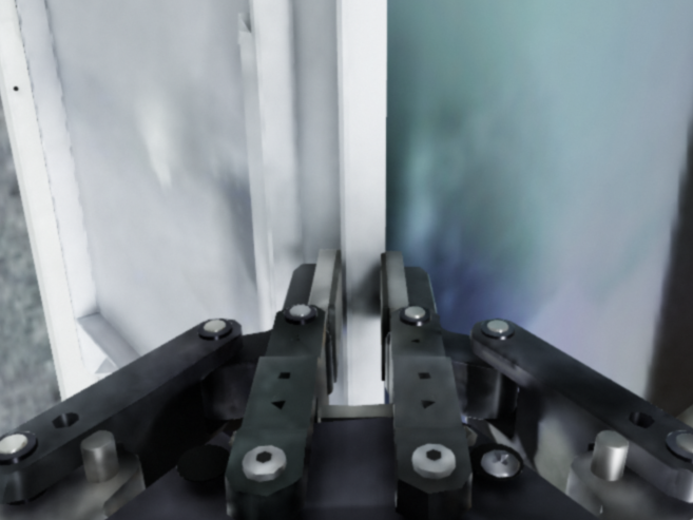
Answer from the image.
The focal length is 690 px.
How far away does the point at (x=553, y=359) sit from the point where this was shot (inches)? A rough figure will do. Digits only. 6
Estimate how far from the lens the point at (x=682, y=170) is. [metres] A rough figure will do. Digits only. 0.32
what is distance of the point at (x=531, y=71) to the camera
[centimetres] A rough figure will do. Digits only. 23
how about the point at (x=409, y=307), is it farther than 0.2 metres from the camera no
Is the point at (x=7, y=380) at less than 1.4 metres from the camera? yes
